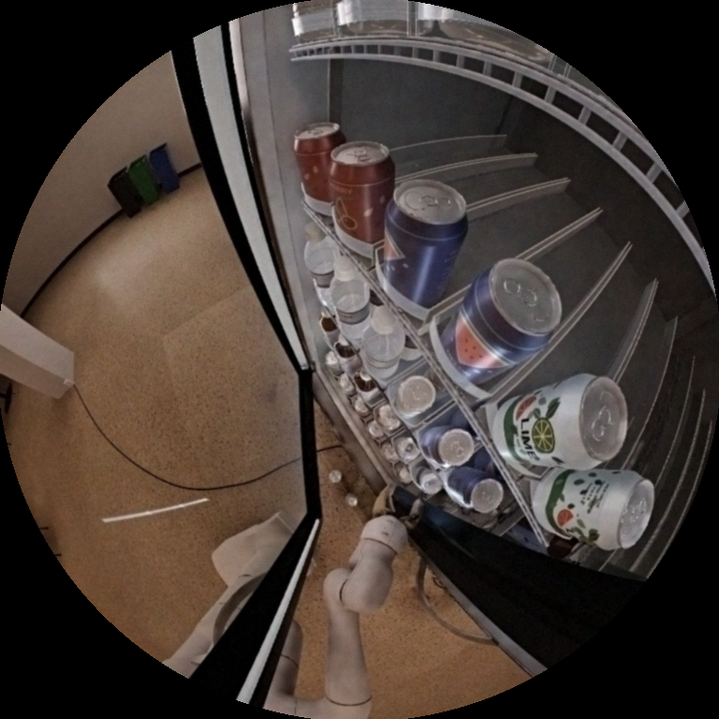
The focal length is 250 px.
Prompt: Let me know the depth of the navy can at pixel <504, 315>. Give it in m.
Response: 0.119 metres

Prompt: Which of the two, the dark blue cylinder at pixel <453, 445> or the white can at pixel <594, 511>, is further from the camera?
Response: the dark blue cylinder

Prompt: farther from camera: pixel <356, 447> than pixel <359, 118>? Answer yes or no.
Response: yes

